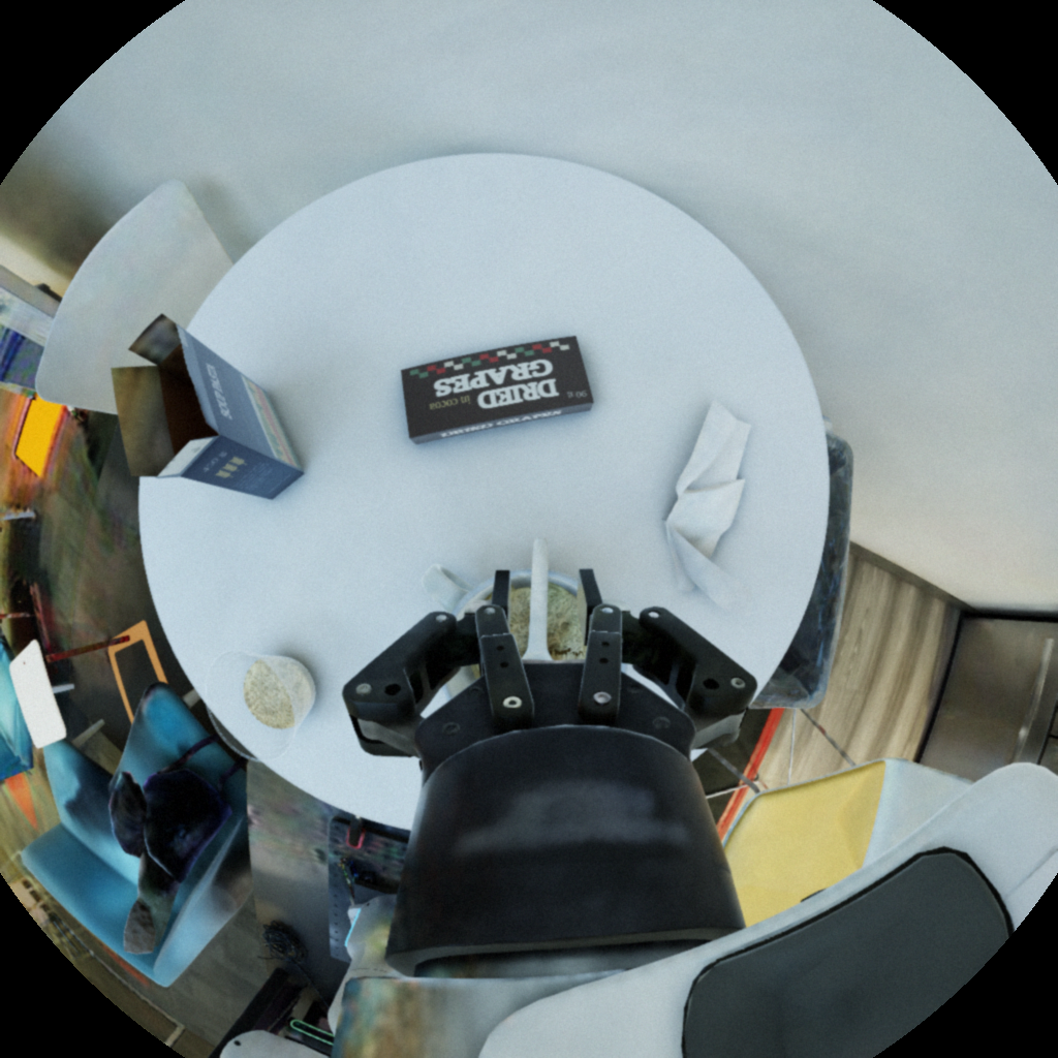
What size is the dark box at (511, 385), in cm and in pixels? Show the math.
True size ≈ 15.4 cm
Opposite edges: (405, 406), (585, 371)
Size in the image = sqrt((585 - 405)^2 + (406 - 371)^2) = 183 px
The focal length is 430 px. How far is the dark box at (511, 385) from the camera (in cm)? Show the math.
Distance = focal length * true size / size in the image = 430 * 15.4 / 183 = 36.2 cm
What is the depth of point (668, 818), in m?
0.064
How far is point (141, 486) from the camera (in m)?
0.361
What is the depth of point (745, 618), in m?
0.350
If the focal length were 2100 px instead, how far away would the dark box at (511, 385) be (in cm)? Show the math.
Distance = focal length * true size / size in the image = 2100 * 15.4 / 183 = 176.7 cm
